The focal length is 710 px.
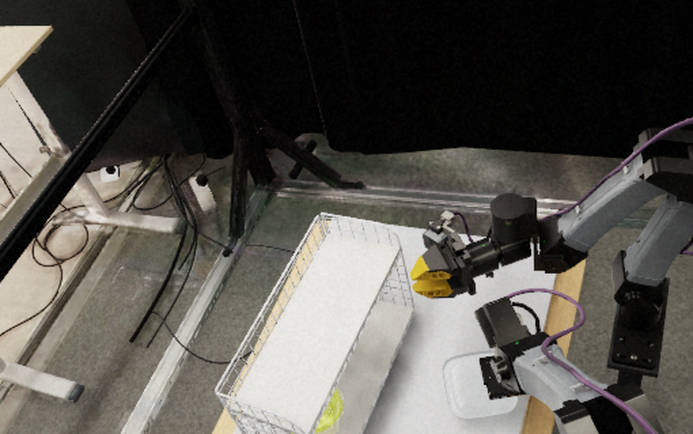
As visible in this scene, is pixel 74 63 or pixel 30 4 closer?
pixel 30 4

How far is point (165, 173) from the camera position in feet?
9.671

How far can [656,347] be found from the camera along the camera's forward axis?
1.268 m

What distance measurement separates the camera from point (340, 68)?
2.279 m

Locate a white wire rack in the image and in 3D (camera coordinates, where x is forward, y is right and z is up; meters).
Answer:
[341,327], at (1.192, -0.009, -0.185)

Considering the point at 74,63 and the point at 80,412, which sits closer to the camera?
the point at 80,412

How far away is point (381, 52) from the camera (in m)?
2.184

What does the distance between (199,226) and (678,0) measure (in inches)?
67.35

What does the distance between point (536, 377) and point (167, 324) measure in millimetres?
1712

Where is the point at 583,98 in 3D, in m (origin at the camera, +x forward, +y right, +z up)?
(2.071, 0.658, 0.329)

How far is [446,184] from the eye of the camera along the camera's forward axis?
8.390ft

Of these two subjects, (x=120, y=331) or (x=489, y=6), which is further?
(x=120, y=331)

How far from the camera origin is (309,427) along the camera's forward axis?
3.525 feet

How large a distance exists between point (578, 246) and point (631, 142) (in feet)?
3.592

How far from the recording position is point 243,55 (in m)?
2.362

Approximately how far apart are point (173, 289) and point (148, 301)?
0.096 meters

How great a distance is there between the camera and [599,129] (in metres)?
2.116

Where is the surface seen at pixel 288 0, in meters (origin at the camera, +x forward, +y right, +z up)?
(2.147, -0.175, 0.646)
